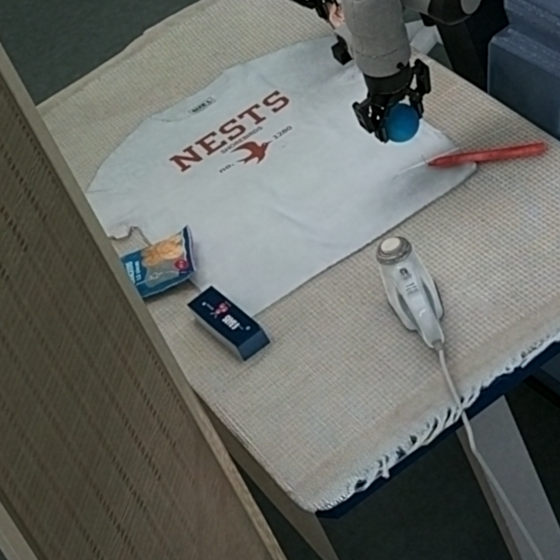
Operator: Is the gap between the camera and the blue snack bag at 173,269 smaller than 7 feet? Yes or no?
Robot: No.
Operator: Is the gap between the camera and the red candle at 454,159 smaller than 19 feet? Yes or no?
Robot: Yes.
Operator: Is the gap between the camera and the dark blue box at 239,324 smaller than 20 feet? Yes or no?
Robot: Yes.
